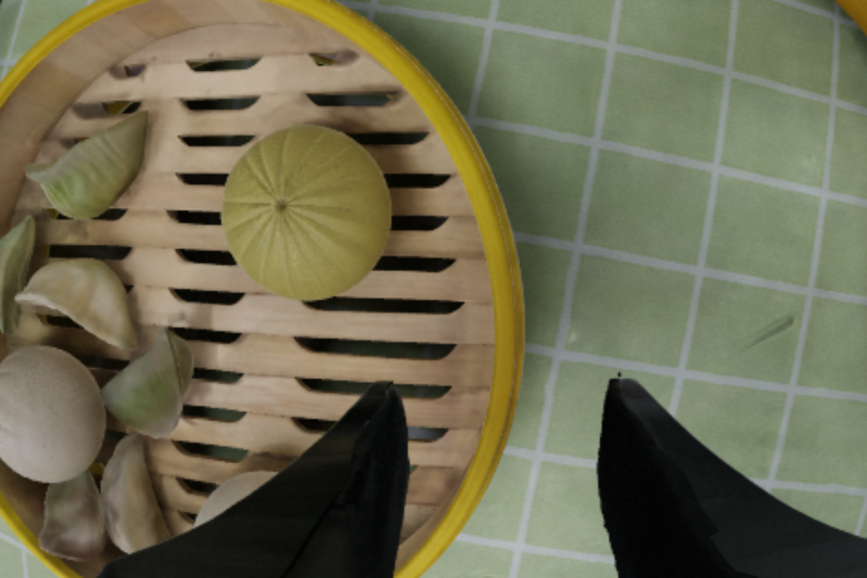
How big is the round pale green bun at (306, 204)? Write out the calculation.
Actual size ≈ 5.1 cm
Endpoints: (306, 124), (306, 299)
Size in pixels = 299 − 124 = 175 px
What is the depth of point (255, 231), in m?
0.167
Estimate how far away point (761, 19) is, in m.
0.237
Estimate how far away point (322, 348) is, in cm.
23.1
